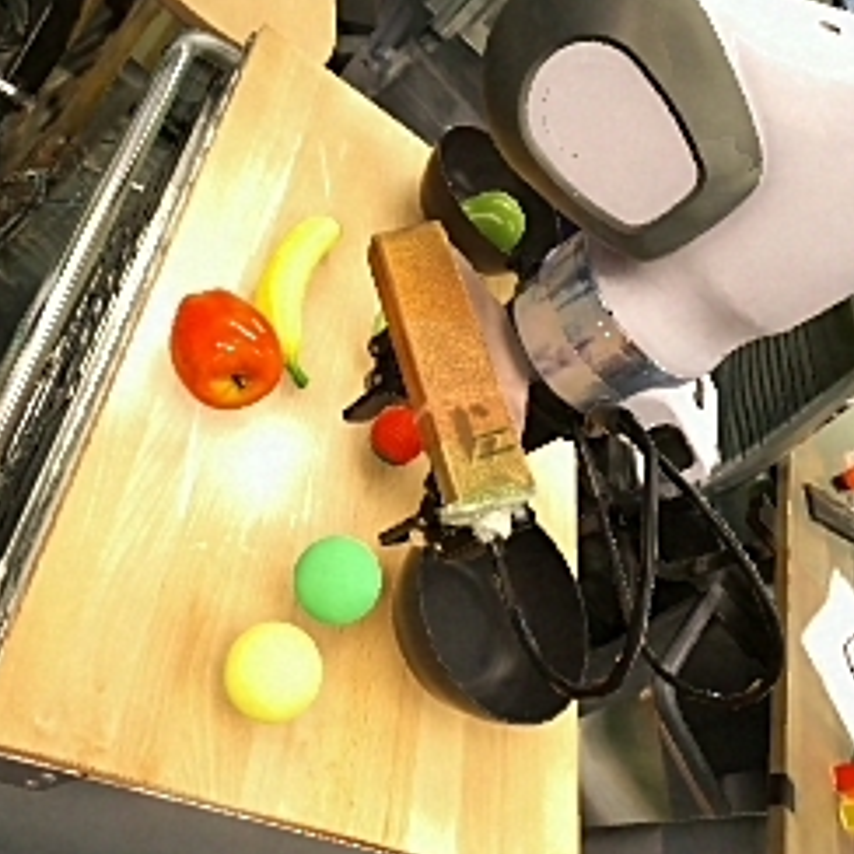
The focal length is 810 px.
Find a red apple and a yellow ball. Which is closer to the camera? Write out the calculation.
Red apple: pixel (222, 376), depth: about 53.7 cm
Yellow ball: pixel (288, 673), depth: about 47.3 cm
Depths: 47.3 < 53.7
Closer: yellow ball
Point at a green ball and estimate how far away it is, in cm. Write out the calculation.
Position in the image: (327, 568)
Edges: (337, 535), (337, 623)
Span in the image = 623 - 535 = 88 px
Physical span: about 5.7 cm
Distance from the camera = focal length * physical span / span in the image = 810 * 5.7 / 88 = 52.5 cm
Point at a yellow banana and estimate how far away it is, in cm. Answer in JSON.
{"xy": [281, 295], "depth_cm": 62.8}
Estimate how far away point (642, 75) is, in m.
0.268
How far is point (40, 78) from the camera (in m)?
1.602
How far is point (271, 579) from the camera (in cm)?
55.8
